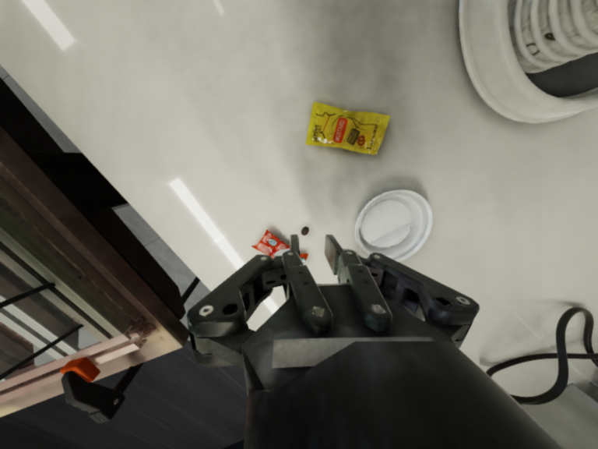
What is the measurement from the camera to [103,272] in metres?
0.26

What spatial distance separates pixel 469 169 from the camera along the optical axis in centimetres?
20.7

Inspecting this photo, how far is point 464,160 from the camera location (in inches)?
7.96

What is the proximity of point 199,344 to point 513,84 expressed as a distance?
0.976 ft

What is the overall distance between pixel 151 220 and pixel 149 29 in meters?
0.17

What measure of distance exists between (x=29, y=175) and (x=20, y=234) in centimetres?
7.7

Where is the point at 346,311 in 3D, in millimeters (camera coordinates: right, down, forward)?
(22, 39, 78)

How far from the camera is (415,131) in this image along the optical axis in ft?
0.61

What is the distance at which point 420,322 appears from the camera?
76mm

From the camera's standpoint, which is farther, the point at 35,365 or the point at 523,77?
the point at 35,365

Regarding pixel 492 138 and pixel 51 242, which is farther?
pixel 51 242

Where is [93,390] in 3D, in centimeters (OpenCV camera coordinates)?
(-31.0, 25.0, 26.2)

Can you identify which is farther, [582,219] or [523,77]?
[582,219]

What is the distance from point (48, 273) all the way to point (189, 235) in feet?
0.59

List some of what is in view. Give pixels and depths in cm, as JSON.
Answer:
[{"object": "white lid", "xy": [382, 225], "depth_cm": 21.9}, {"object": "small yellow packet", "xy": [353, 131], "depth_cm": 17.7}, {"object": "black cable", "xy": [563, 325], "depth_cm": 27.9}]

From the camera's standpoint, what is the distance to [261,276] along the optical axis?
0.374 ft

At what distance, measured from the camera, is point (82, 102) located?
0.512 feet

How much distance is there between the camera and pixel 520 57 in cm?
14.6
